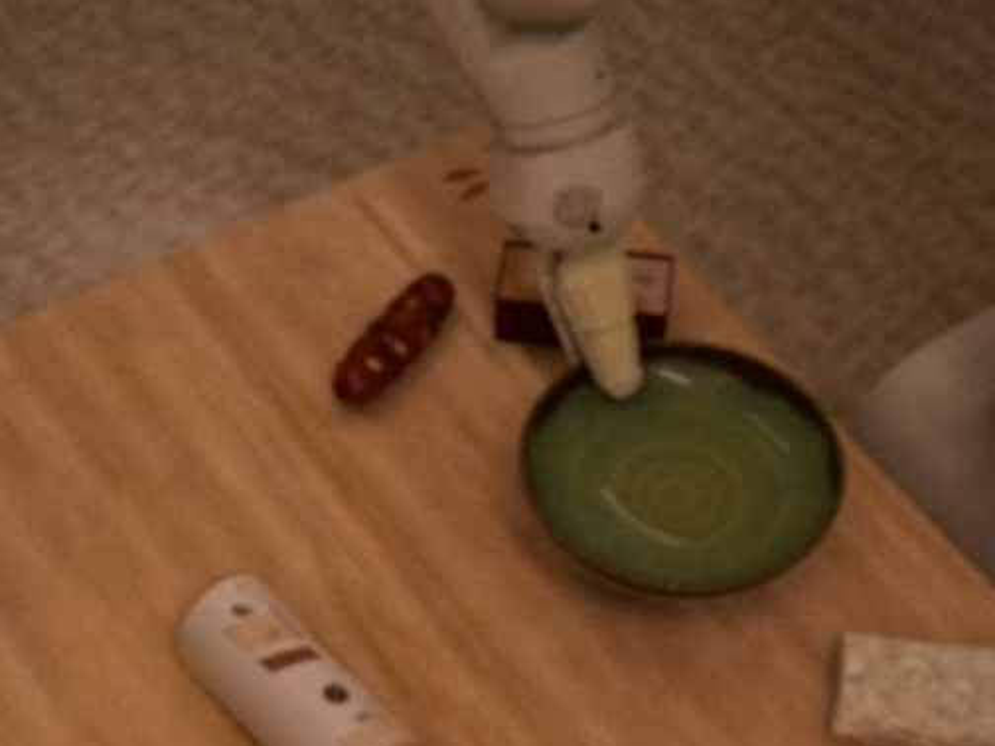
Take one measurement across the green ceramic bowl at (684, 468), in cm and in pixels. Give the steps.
True span: about 20.1 cm
Edges: (519, 470), (846, 470)
Apparent span = 846 - 519 = 327 px
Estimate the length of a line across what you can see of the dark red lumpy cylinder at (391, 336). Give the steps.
True span: about 4.3 cm
Edges: (373, 318), (417, 362)
Apparent span = sqrt((417 - 373)^2 + (362 - 318)^2) = 62 px
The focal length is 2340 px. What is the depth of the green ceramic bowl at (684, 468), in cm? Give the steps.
Depth = focal length * true span / apparent span = 2340 * 20.1 / 327 = 143.8 cm
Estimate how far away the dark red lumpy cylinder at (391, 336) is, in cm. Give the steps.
Depth = focal length * true span / apparent span = 2340 * 4.3 / 62 = 162.3 cm
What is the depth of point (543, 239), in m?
1.44
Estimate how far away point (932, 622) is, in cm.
146.1
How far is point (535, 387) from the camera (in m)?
1.60
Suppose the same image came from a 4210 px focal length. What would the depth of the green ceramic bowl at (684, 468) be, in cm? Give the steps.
Depth = focal length * true span / apparent span = 4210 * 20.1 / 327 = 258.8 cm
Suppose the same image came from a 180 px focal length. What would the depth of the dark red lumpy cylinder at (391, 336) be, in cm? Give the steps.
Depth = focal length * true span / apparent span = 180 * 4.3 / 62 = 12.5 cm
